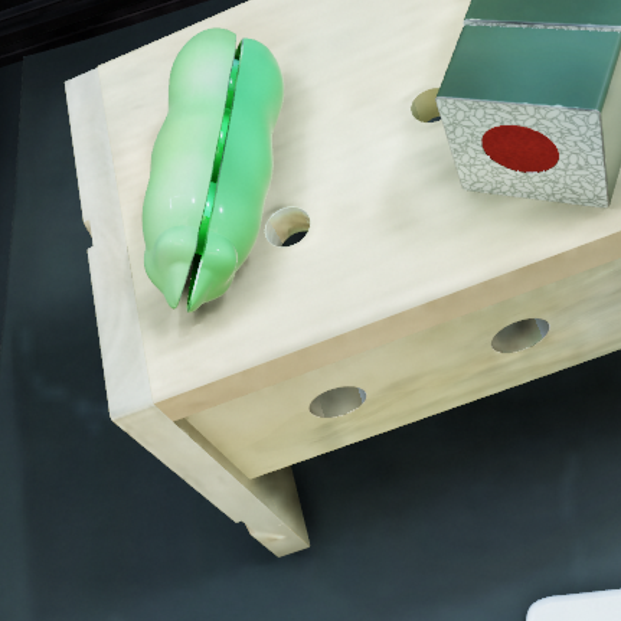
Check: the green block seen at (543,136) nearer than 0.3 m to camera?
Yes

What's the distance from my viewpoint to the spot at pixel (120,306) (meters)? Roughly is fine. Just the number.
0.27

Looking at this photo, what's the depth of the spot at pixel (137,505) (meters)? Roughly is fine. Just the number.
0.39

